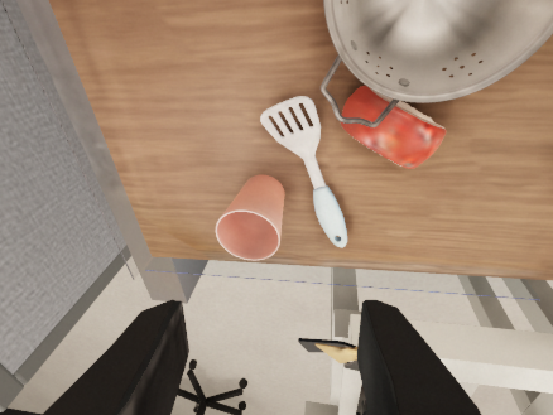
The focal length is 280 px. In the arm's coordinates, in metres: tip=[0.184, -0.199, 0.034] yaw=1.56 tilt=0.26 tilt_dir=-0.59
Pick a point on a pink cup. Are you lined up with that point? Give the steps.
Pink cup: pixel (255, 218)
Where the gripper would land: (306, 156)
Offset right in the picture ≈ -0.036 m
Offset up in the picture ≈ -0.051 m
Picture right, in the arm's axes = (cos(yaw), sin(yaw)) = (cos(1.56), sin(1.56)) = (0.011, 1.000)
Picture up, in the arm's axes = (-sin(yaw), cos(yaw)) = (-1.000, 0.011)
Move = offset right · picture right + offset up · picture up = -0.036 · (0.011, 1.000) + (-0.051) · (-1.000, 0.011) = (0.051, -0.037) m
New position = tip + move = (0.184, -0.199) + (0.051, -0.037) = (0.235, -0.236) m
Length of the move = √(0.051² + (-0.037)²) = 0.063 m
Lined up (within 0.02 m)? 0.063 ≥ 0.02, so no
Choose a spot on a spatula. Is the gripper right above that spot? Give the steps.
Spatula: pixel (326, 202)
Where the gripper would land: (306, 156)
Offset right in the picture ≈ 0.016 m
Offset up in the picture ≈ -0.033 m
Picture right, in the arm's axes = (cos(yaw), sin(yaw)) = (cos(1.56), sin(1.56)) = (0.011, 1.000)
Picture up, in the arm's axes = (-sin(yaw), cos(yaw)) = (-1.000, 0.011)
Move = offset right · picture right + offset up · picture up = 0.016 · (0.011, 1.000) + (-0.033) · (-1.000, 0.011) = (0.033, 0.016) m
New position = tip + move = (0.184, -0.199) + (0.033, 0.016) = (0.217, -0.183) m
Length of the move = √(0.033² + 0.016²) = 0.037 m
Lined up (within 0.02 m)? 0.037 ≥ 0.02, so no
